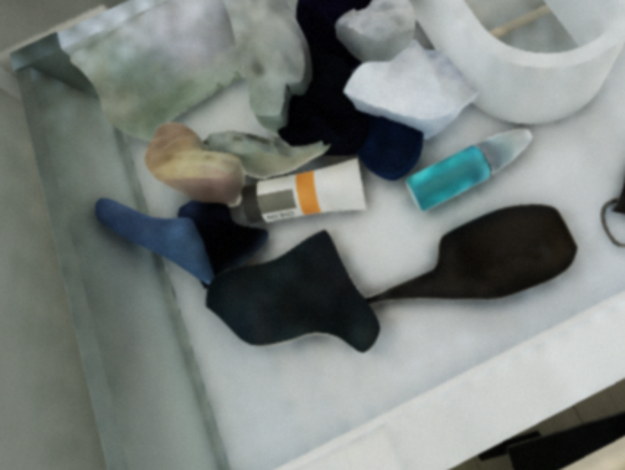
Operator: Which of point column 311, row 337 and the black hairbrush near column 528, row 244 is the camera farther from? Answer in a sentence.
Robot: Comparing the black hairbrush near column 528, row 244 and point column 311, row 337, the more distant object is point column 311, row 337.
Operator: Can you tell how far point column 578, row 445 is from the camera? A rough figure will do. Answer in a sentence.
Robot: The scene depth at point column 578, row 445 is 71 centimeters.
Operator: How far away from the viewer does point column 311, row 279 sit? A rough figure will do. Answer in a sentence.
Robot: From the lens, point column 311, row 279 is about 32 centimeters away.
Operator: Would you say point column 96, row 303 or point column 192, row 297 is farther from the camera? Answer in a sentence.
Robot: Of point column 96, row 303 and point column 192, row 297, the one farther from the camera is point column 192, row 297.
Operator: How much distance separates the camera from point column 364, row 404? A rough figure will do. Answer in a sentence.
Robot: Point column 364, row 404 is at a depth of 32 centimeters.
